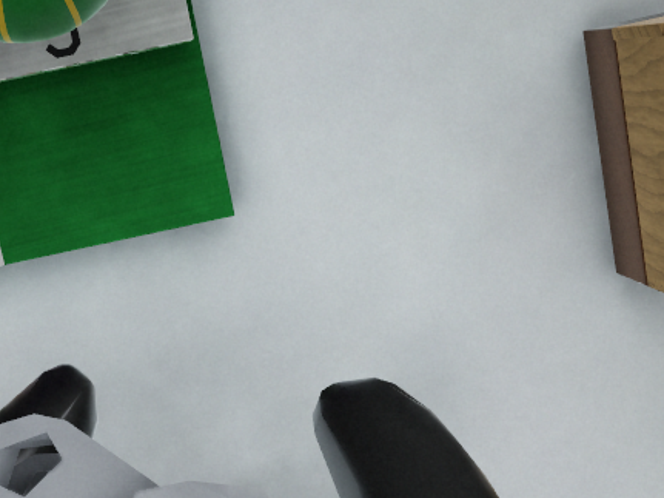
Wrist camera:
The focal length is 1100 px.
Query: Camera distance of the spot at <43, 301>?
(A) 0.49 m (B) 0.27 m
Result: B
Query: Report the depth value at the spot at <660, 23>.
(A) 0.15 m (B) 0.24 m
Result: B
Query: Which is closer: the spot at <147, 36>, the spot at <515, 321>?
(A) the spot at <147, 36> (B) the spot at <515, 321>
Result: A
Query: How far are the spot at <660, 23> and the spot at <253, 213> from each other?
(A) 0.22 m (B) 0.10 m (C) 0.46 m (D) 0.05 m
Result: B
